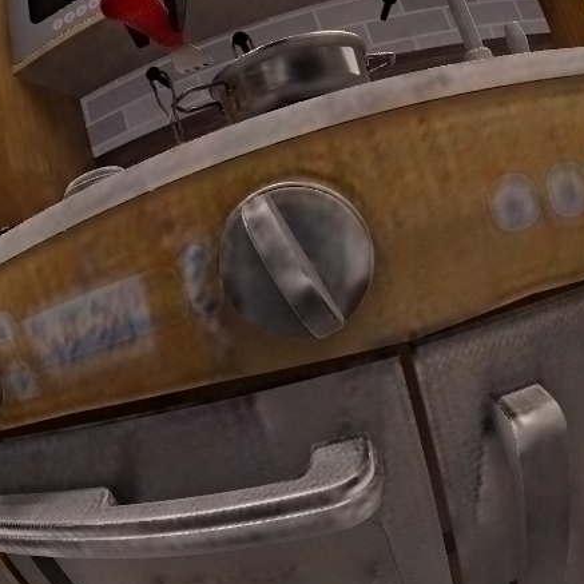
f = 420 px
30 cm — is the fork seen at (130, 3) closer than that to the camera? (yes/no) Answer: Yes
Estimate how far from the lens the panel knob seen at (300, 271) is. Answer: 12.0 cm
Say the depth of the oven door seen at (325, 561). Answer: 20.0 cm
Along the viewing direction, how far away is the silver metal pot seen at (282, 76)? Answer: 19.3 cm
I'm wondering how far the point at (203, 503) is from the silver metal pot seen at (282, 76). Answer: 19.7 cm
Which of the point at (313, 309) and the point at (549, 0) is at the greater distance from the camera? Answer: The point at (549, 0)
